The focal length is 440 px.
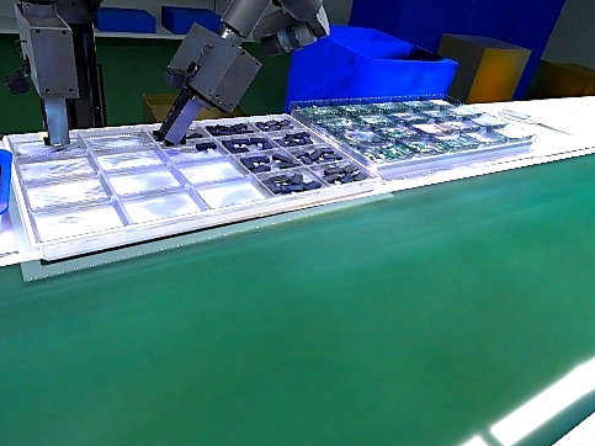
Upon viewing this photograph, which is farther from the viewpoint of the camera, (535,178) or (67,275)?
(535,178)

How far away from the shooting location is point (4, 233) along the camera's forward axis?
0.506 metres

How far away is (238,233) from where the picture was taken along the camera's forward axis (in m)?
0.583

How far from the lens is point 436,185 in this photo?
0.804 m

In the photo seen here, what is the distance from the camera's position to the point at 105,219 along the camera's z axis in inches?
20.81

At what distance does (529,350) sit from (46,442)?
469mm

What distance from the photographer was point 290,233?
23.69 inches

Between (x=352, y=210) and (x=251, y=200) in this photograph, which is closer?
(x=251, y=200)

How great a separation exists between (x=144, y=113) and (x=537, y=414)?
1983 mm

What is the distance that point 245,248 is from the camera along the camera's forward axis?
1.833ft

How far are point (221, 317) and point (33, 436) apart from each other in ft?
0.606

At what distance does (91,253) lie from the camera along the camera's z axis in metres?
0.506

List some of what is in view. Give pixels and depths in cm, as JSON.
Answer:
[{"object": "clear divided tray", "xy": [161, 200], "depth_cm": 58.4}]

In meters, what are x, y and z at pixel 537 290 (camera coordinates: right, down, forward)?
(0.316, 0.088, 0.579)

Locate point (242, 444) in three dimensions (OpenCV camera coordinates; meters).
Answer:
(-0.044, 0.175, 0.346)

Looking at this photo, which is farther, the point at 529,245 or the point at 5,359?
the point at 529,245

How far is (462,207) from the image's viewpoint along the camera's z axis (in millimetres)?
745

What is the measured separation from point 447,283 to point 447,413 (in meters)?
0.196
